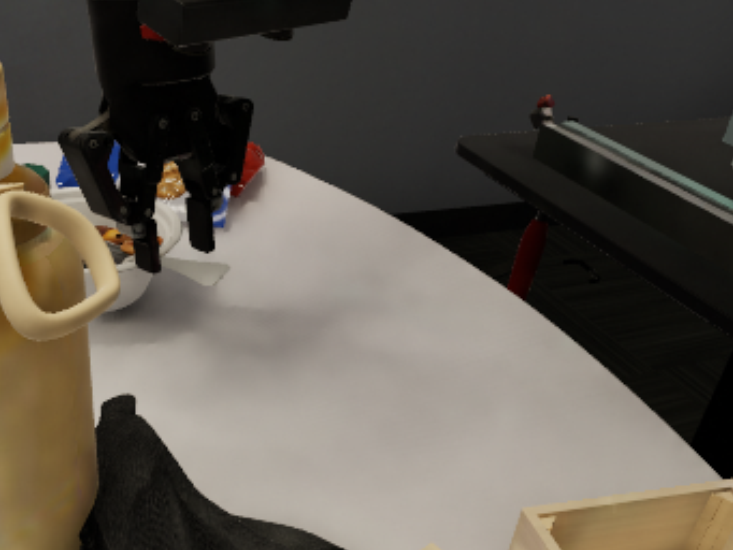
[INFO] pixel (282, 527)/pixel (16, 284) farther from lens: Pixel (282, 527)
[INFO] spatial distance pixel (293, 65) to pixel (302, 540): 1.895 meters
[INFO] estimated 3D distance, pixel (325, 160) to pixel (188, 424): 1.879 meters
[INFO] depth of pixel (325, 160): 2.358 meters
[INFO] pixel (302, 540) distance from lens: 0.418 meters
